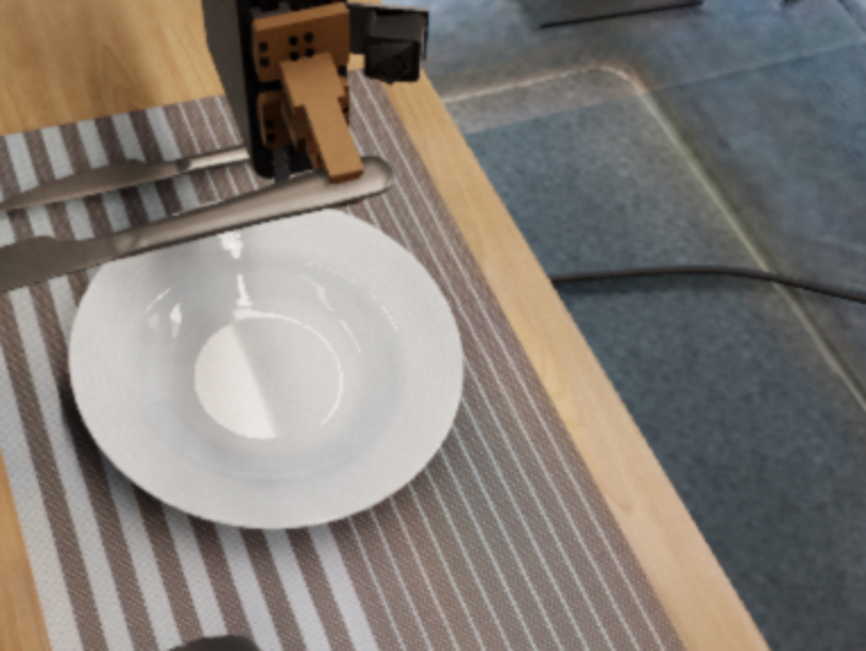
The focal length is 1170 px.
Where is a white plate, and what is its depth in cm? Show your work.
Location: (266, 316)
Edge pixels: (86, 425), (457, 332)
Apparent span = sqrt((457 - 86)^2 + (425 - 332)^2) = 382 px
Actual span: about 20.6 cm
Distance = focal length * actual span / apparent span = 1170 * 20.6 / 382 = 63.1 cm
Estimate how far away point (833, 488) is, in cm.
140.1
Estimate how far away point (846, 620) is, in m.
1.306
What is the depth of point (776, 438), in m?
1.431
